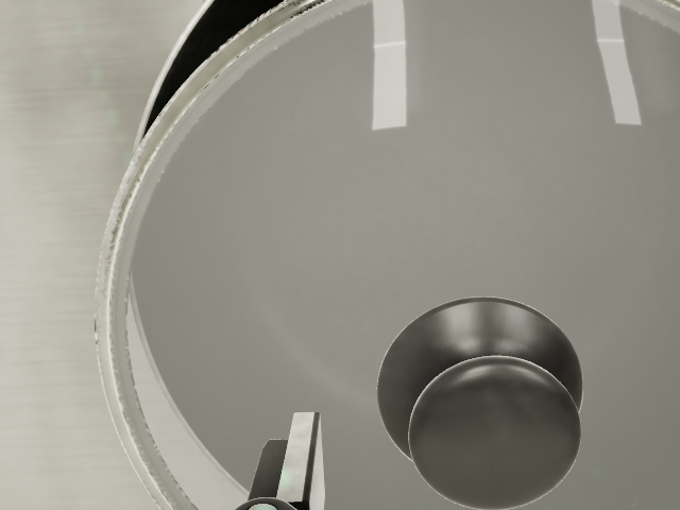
Input: Is the surface at (492, 506) or the surface at (71, 408) the nearer one? Reply in plain English.
Output: Should be the surface at (492, 506).
Input: At what distance from the camera does the surface at (160, 78) appear? No need to be exact. Reply in plain English.
Output: The surface at (160, 78) sits about 19cm away.
Input: Camera-wise, the surface at (504, 322) or the surface at (94, 18), which is closer? Reply in plain English.
Output: Looks like the surface at (504, 322).
Input: What depth does the camera see the surface at (140, 493) at? No need to be exact. Reply in plain English.
Output: 34cm.
